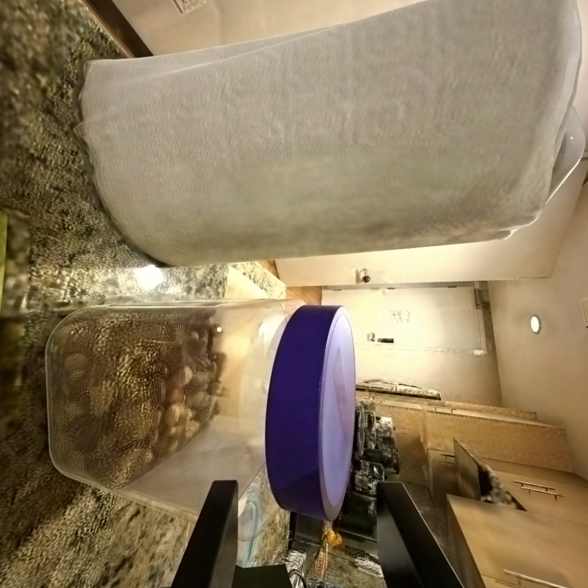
Query: Could you estimate how far the white paper towel roll located at (293,142) is from the camera? (Unit: centimeters) A rough figure will do. Format: JSON
Result: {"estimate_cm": 14}
Query: which of the spot at pixel (68,127) and the spot at pixel (462,10) does the camera see from farther away
Format: JSON
Result: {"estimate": "spot at pixel (68,127)"}
Query: Not the pixel distance, the real one: how far is the spot at pixel (69,59) from the white paper towel roll located at (293,142)? (Unit: centimeters) A rough figure will do. Format: JSON
Result: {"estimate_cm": 18}
Query: the depth at the spot at pixel (53,503)? (Unit: centimeters) A rough figure will do. Format: JSON
Result: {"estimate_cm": 17}
Query: Who's closer to the camera, the spot at pixel (69,59) or the spot at pixel (216,68)? Format: JSON
Result: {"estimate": "spot at pixel (216,68)"}
